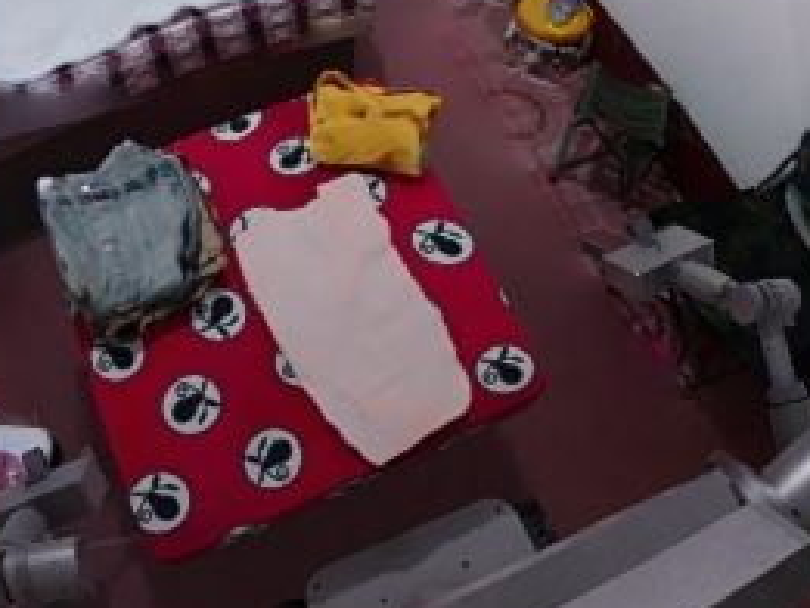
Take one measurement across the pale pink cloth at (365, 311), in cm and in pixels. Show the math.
Real size ≈ 28.4 cm
Opposite edges: (286, 356), (415, 284)
Size in the image = √((415 − 286)² + (356 − 284)²) = 148 px
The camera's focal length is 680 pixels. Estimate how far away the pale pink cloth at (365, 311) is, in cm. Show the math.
Distance from the camera = focal length × real size / size in the image = 680 × 28.4 / 148 = 130.5 cm
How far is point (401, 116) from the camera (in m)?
1.38
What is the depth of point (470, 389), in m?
1.27
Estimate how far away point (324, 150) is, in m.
1.35
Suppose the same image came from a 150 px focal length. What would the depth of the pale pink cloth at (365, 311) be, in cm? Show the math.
Distance from the camera = focal length × real size / size in the image = 150 × 28.4 / 148 = 28.8 cm
